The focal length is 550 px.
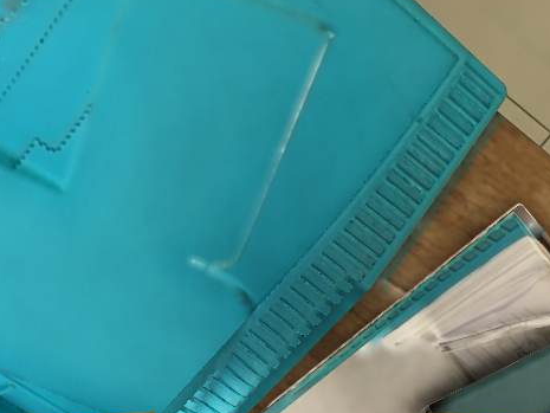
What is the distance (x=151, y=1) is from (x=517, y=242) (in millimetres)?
165

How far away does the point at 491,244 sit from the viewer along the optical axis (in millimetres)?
215

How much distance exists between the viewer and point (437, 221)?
0.732 feet

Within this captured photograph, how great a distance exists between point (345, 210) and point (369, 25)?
0.072 meters

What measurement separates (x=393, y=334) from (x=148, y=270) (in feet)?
0.337

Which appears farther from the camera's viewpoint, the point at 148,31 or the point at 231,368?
the point at 231,368

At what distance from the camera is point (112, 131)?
0.682ft

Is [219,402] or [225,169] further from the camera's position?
[219,402]

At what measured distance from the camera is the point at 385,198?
0.216m

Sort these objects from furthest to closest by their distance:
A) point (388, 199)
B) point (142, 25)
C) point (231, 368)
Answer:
point (231, 368) > point (388, 199) > point (142, 25)

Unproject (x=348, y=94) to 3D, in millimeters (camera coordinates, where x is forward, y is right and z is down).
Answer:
(203, 28, -43)

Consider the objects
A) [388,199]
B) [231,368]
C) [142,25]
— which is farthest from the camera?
[231,368]

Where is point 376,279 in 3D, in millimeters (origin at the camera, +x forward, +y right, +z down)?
(232, 43, 31)

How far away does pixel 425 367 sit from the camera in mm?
223

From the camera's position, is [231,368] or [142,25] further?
[231,368]

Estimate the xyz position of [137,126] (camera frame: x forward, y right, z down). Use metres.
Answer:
(0.207, -0.052, -0.031)

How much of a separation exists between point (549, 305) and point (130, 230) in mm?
167

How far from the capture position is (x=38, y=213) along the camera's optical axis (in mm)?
219

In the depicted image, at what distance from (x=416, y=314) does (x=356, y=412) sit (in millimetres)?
48

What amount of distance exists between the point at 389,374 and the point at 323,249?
2.26 inches

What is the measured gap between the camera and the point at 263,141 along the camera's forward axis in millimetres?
209

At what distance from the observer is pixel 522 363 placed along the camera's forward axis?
20.7cm

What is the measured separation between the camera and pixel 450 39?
195 millimetres
